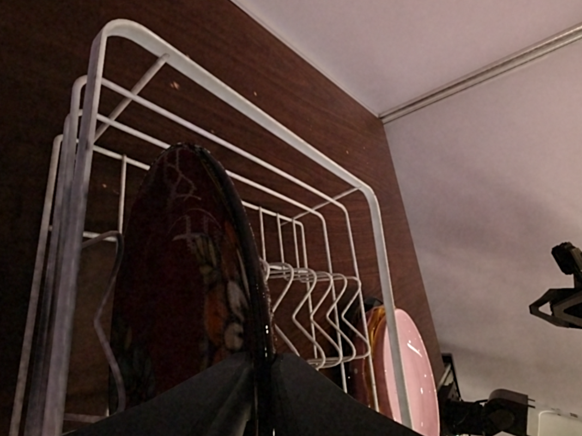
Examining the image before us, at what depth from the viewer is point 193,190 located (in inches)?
4.84

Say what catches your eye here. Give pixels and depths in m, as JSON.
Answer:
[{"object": "white wire dish rack", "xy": [54, 313], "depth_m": 0.126}]

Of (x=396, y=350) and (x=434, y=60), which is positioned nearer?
(x=396, y=350)

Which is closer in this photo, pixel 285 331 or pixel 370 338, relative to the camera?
pixel 285 331

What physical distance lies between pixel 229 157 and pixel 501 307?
0.832 m

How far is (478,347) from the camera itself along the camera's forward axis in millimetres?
874

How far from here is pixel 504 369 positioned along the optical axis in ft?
2.756

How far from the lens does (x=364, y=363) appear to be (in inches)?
16.25

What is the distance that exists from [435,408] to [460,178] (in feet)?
2.046

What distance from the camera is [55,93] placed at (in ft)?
0.756

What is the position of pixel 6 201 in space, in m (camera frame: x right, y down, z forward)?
(-0.170, -0.010, 0.190)

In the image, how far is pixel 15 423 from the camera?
0.486 ft

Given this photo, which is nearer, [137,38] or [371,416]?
[371,416]

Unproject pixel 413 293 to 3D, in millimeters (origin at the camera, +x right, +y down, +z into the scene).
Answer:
(296, 184, 798)

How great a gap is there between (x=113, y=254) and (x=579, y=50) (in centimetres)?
105.2

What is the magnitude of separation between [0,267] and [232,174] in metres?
0.167

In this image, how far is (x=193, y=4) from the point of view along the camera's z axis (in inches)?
15.26

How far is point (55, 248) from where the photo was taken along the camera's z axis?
155mm
